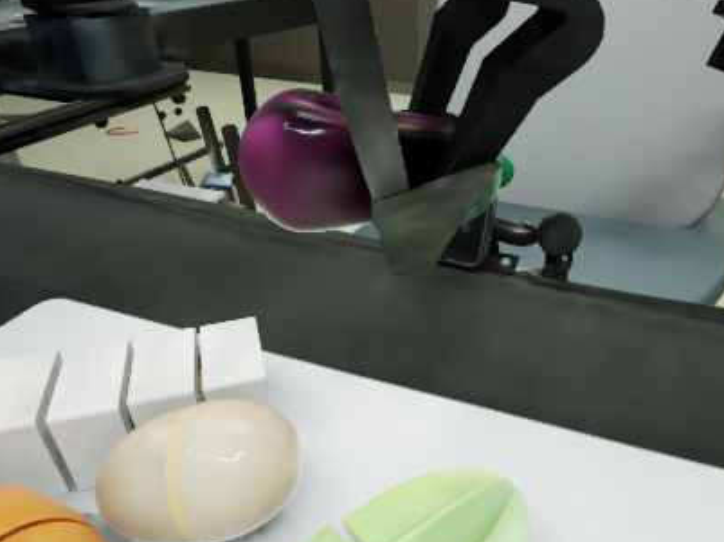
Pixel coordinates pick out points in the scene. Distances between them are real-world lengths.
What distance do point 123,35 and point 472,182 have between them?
613mm

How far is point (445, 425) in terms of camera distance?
0.218 m

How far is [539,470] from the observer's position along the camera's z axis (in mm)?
197

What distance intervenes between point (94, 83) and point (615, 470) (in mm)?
624

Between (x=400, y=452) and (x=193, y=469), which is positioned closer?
(x=193, y=469)

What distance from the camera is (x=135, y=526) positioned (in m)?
0.165

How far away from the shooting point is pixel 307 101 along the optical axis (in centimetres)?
14.3

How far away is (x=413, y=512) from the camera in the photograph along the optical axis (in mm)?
149

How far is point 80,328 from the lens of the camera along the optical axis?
28.5cm

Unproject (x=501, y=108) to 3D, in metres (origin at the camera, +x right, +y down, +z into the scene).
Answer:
(0.029, -0.034, 0.110)

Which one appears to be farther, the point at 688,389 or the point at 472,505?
the point at 688,389

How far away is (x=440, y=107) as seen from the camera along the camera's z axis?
6.52 inches

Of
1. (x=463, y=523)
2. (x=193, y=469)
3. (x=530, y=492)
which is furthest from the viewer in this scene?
(x=530, y=492)

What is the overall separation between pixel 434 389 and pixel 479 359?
3.1 centimetres

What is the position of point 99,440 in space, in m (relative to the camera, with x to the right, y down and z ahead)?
(-0.085, 0.056, 0.192)

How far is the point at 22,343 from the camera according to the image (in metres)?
0.277

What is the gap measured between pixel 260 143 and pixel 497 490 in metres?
0.112
